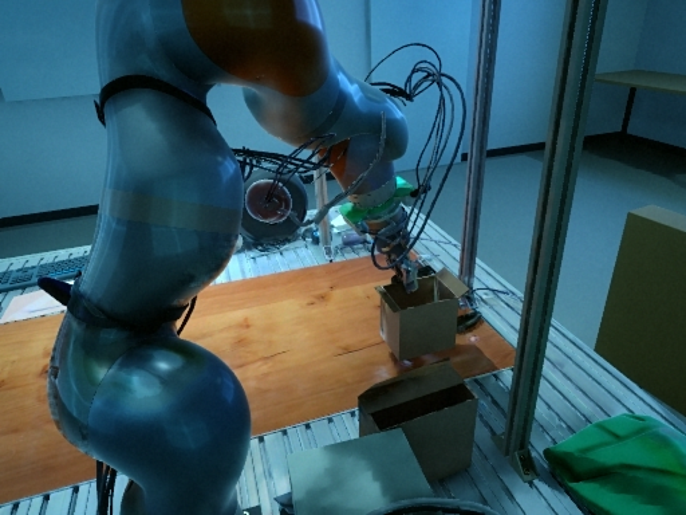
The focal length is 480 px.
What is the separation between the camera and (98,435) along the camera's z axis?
1.430 ft

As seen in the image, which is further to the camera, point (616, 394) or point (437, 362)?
point (616, 394)

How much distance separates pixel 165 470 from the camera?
43.1 cm

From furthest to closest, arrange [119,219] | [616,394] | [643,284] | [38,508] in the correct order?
1. [643,284]
2. [616,394]
3. [38,508]
4. [119,219]

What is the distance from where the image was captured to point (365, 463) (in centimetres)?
63.5

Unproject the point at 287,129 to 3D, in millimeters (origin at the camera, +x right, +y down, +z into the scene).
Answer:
(-71, -164, 612)

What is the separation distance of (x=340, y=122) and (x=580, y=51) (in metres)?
0.297

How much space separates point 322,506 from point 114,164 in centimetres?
45.5

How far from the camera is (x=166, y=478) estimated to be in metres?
0.436

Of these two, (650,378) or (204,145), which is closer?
(204,145)

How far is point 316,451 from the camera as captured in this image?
0.656 m

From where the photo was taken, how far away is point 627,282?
190.8cm

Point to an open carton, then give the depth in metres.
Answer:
(414, 396), 0.739 metres

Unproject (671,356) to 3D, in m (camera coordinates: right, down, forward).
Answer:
(1.250, 0.374, 1.811)

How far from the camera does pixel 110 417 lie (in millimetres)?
429

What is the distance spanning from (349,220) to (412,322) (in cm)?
24.1

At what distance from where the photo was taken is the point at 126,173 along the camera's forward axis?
424 mm

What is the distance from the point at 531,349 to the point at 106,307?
22.05 inches
